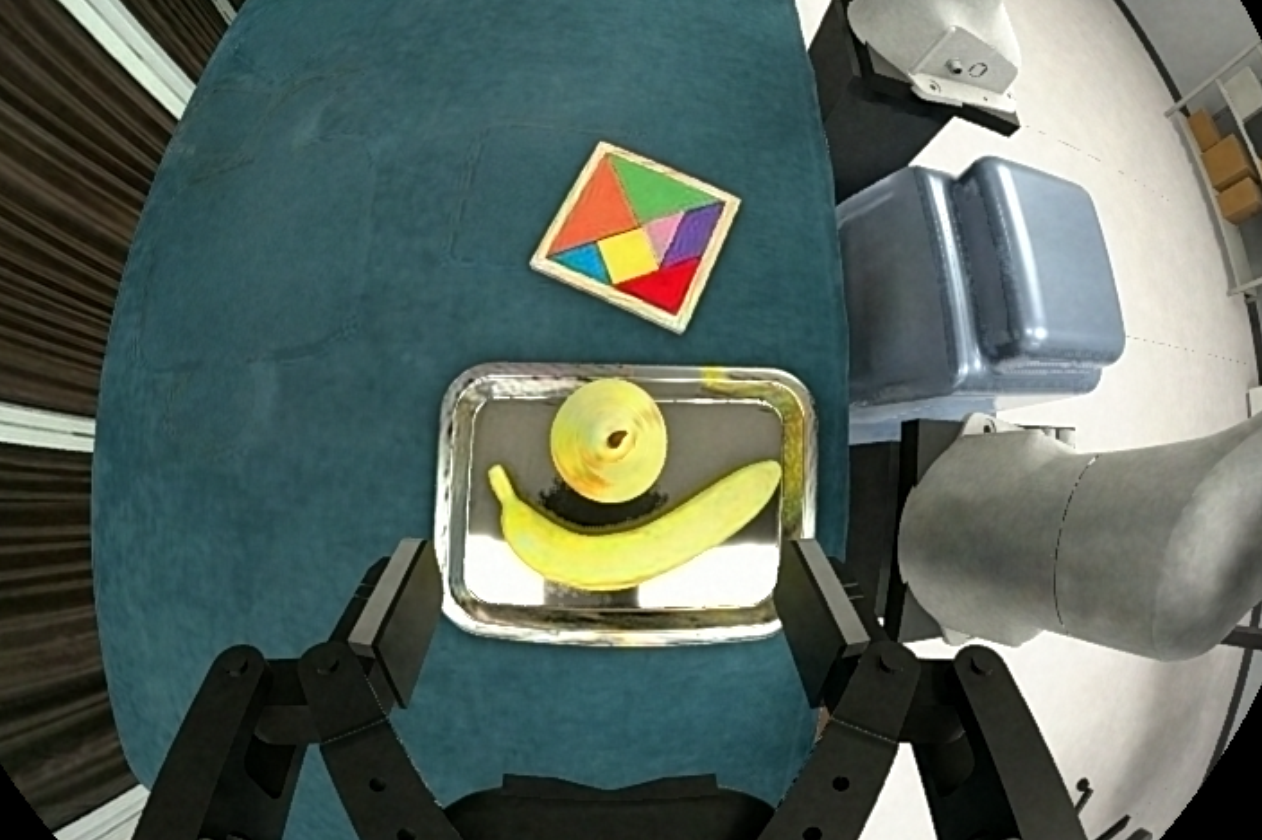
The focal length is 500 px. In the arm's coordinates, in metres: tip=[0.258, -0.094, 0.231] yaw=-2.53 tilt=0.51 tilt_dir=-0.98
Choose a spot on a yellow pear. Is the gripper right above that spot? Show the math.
Yellow pear: pixel (602, 437)
Going straight down, the gripper lands at: (604, 502)
Offset right in the picture ≈ -0.002 m
Offset up in the picture ≈ 0.037 m
Picture right, in the arm's axes = (cos(yaw), sin(yaw)) = (cos(-2.53), sin(-2.53)) = (-0.819, -0.574)
Picture up, in the arm's axes = (-sin(yaw), cos(yaw)) = (0.574, -0.819)
Move = offset right · picture right + offset up · picture up = -0.002 · (-0.819, -0.574) + 0.037 · (0.574, -0.819) = (0.023, -0.029) m
New position = tip + move = (0.258, -0.094) + (0.023, -0.029) = (0.281, -0.123) m
Distance to move = √(0.023² + (-0.029)²) = 0.037 m
Lined up (within 0.02 m)? 0.037 ≥ 0.02, so no
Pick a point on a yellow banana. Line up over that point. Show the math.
Yellow banana: pixel (593, 568)
Going straight down, the gripper lands at: (604, 502)
Offset right in the picture ≈ -0.007 m
Offset up in the picture ≈ -0.040 m
Picture right, in the arm's axes = (cos(yaw), sin(yaw)) = (cos(-2.53), sin(-2.53)) = (-0.819, -0.574)
Picture up, in the arm's axes = (-sin(yaw), cos(yaw)) = (0.574, -0.819)
Move = offset right · picture right + offset up · picture up = -0.007 · (-0.819, -0.574) + (-0.040) · (0.574, -0.819) = (-0.017, 0.037) m
New position = tip + move = (0.258, -0.094) + (-0.017, 0.037) = (0.241, -0.057) m
Distance to move = √((-0.017)² + 0.037²) = 0.041 m
Lined up before moving (within 0.02 m)? 0.041 ≥ 0.02, so no
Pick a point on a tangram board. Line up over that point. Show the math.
Tangram board: pixel (614, 297)
Going straight down, the gripper lands at: (604, 502)
Offset right in the picture ≈ 0.007 m
Offset up in the picture ≈ 0.138 m
Picture right, in the arm's axes = (cos(yaw), sin(yaw)) = (cos(-2.53), sin(-2.53)) = (-0.819, -0.574)
Picture up, in the arm's axes = (-sin(yaw), cos(yaw)) = (0.574, -0.819)
Move = offset right · picture right + offset up · picture up = 0.007 · (-0.819, -0.574) + 0.138 · (0.574, -0.819) = (0.073, -0.117) m
New position = tip + move = (0.258, -0.094) + (0.073, -0.117) = (0.331, -0.211) m
Distance to move = √(0.073² + (-0.117)²) = 0.138 m
Lined up before moving (within 0.02 m)? 0.138 ≥ 0.02, so no
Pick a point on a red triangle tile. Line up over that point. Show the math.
Red triangle tile: pixel (665, 286)
Going straight down, the gripper lands at: (604, 502)
Offset right in the picture ≈ 0.043 m
Offset up in the picture ≈ 0.146 m
Picture right, in the arm's axes = (cos(yaw), sin(yaw)) = (cos(-2.53), sin(-2.53)) = (-0.819, -0.574)
Picture up, in the arm's axes = (-sin(yaw), cos(yaw)) = (0.574, -0.819)
Move = offset right · picture right + offset up · picture up = 0.043 · (-0.819, -0.574) + 0.146 · (0.574, -0.819) = (0.049, -0.144) m
New position = tip + move = (0.258, -0.094) + (0.049, -0.144) = (0.307, -0.238) m
Distance to move = √(0.049² + (-0.144)²) = 0.152 m
Lined up before moving (within 0.02 m)? 0.152 ≥ 0.02, so no
